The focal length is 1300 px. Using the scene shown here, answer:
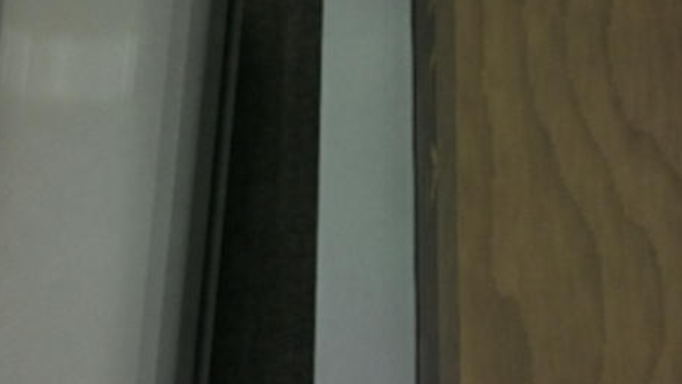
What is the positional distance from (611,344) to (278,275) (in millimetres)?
942

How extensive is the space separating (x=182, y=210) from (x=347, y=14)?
1.511ft

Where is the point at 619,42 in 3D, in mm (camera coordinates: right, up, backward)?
(32, 17, -148)

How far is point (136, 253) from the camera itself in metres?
0.772

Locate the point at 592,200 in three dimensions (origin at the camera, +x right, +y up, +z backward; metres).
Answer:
(0.029, -0.001, -0.147)

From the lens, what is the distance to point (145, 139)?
0.778 m

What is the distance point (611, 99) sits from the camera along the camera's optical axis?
0.485 feet

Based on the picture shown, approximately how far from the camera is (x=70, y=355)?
0.763 m

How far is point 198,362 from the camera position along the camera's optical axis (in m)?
0.867

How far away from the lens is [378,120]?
1.133ft

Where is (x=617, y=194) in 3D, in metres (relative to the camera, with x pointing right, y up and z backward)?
(0.031, 0.000, -0.147)

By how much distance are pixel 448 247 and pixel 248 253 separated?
0.926m

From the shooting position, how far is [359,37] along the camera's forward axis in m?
0.348

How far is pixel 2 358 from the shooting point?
76.4cm

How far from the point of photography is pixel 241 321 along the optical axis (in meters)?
1.079
